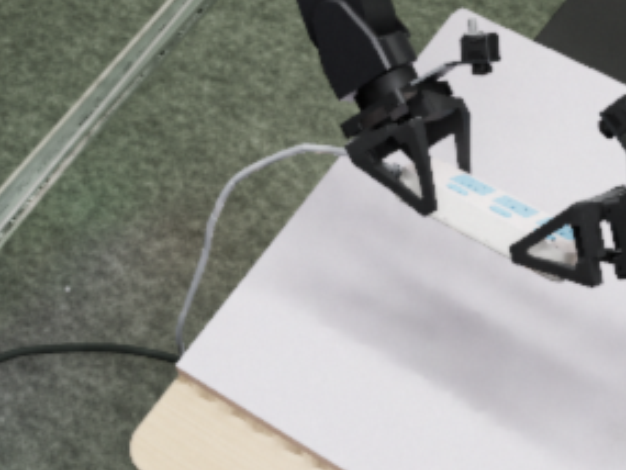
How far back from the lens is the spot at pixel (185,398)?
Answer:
1.52 metres.
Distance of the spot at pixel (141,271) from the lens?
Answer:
2.33 metres.
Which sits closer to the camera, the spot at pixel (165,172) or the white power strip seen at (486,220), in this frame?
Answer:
The white power strip seen at (486,220).
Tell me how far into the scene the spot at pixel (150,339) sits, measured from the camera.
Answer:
2.27 metres.
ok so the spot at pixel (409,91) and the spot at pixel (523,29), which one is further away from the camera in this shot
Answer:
The spot at pixel (523,29).
